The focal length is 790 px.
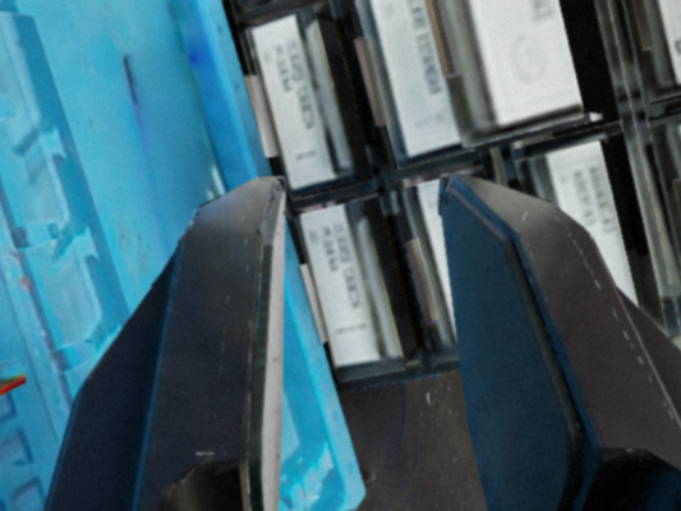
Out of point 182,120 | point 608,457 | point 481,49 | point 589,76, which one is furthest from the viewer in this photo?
point 589,76

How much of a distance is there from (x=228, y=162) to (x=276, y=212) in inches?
4.88

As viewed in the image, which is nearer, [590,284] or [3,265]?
[590,284]

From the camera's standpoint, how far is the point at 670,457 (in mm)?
54

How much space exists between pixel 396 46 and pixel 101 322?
0.10m

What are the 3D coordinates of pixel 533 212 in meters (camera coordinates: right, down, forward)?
(0.020, -0.004, 0.080)

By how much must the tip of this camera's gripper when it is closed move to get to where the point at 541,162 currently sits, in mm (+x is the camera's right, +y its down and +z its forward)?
(46, -14, 91)

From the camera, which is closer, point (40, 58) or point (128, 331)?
point (128, 331)

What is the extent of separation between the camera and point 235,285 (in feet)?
0.22

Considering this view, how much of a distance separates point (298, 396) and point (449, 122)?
8.2 cm

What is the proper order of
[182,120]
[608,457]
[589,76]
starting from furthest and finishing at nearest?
1. [589,76]
2. [182,120]
3. [608,457]

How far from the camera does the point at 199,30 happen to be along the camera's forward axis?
0.662ft

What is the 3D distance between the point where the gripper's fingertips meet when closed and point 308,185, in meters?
0.11

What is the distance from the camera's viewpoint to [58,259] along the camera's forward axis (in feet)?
0.48

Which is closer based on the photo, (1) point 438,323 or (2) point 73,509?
(2) point 73,509

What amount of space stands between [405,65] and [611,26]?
50 mm

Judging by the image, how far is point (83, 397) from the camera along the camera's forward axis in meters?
0.07

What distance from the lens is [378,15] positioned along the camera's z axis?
0.658 ft

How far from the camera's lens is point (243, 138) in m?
0.20

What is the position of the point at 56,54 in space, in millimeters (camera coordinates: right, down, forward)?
(-57, -40, 159)

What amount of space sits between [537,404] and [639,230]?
264mm

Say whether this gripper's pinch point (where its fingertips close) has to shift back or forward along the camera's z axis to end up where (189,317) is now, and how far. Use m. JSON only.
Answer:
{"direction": "back", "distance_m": 0.040}

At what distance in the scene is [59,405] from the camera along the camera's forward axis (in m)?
0.14

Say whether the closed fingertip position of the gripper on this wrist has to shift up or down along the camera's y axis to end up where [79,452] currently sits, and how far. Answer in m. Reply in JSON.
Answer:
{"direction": "down", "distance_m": 0.024}

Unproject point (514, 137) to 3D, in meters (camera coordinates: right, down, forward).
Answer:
(0.030, -0.020, 0.137)

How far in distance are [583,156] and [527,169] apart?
1.4 centimetres

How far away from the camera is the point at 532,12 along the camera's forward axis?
12.5cm
